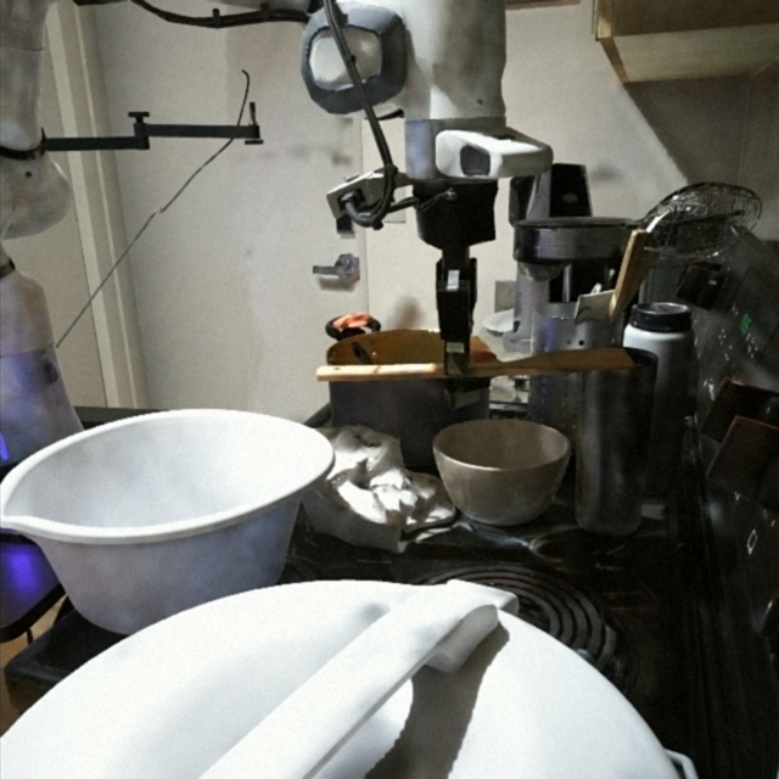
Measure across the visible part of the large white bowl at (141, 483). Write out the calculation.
Actual span: about 25.1 cm
Edge pixels: (45, 554), (334, 454)
Span in pixels = sqrt((334 - 45)^2 + (554 - 454)^2) = 306 px
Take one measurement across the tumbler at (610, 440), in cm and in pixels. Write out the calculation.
Actual span: about 7.3 cm
Edge pixels: (576, 437), (648, 444)
Span in pixels = sqrt((648 - 576)^2 + (444 - 437)^2) = 72 px
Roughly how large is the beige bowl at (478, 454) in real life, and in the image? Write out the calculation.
Actual span: about 13.6 cm
Edge pixels: (439, 472), (564, 472)
Span in pixels = 564 - 439 = 125 px
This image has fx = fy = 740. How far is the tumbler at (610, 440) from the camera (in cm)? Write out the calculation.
Depth = focal length * actual span / span in pixels = 740 * 7.3 / 72 = 75.0 cm
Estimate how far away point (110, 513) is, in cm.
74.9
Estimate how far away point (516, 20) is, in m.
1.810
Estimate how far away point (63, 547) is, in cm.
57.3
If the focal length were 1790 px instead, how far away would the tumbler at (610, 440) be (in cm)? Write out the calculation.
Depth = focal length * actual span / span in pixels = 1790 * 7.3 / 72 = 181.5 cm
